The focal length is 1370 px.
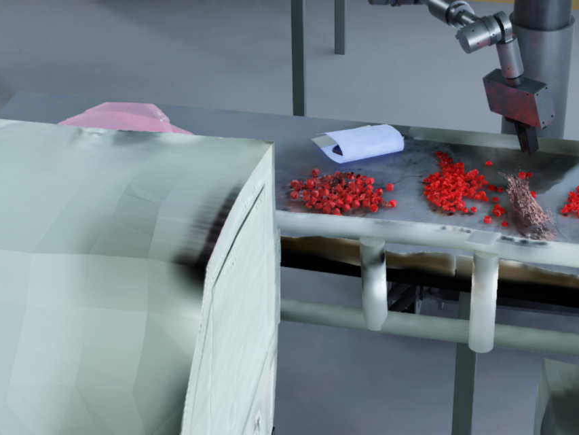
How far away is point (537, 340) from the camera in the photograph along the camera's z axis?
8.182 feet

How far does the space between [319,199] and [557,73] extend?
2.730 feet

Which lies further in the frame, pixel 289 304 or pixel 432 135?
pixel 432 135

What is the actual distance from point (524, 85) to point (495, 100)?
0.09 m

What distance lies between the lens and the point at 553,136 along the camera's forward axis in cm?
339.5

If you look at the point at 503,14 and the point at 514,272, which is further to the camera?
the point at 503,14

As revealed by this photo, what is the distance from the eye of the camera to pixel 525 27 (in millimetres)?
3263

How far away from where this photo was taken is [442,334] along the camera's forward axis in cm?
253.1

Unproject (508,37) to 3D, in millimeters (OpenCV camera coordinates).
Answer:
(436, -358, 2735)

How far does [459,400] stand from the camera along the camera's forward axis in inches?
110.35

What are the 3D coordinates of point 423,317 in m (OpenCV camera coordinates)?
(0.250, 0.185, 2.546)

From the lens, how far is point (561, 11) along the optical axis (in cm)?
323.3

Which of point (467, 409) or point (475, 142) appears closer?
point (467, 409)

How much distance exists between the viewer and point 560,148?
2986 millimetres

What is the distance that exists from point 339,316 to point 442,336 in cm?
19.4

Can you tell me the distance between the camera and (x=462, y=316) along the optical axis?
106.11 inches

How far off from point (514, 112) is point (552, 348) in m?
0.57
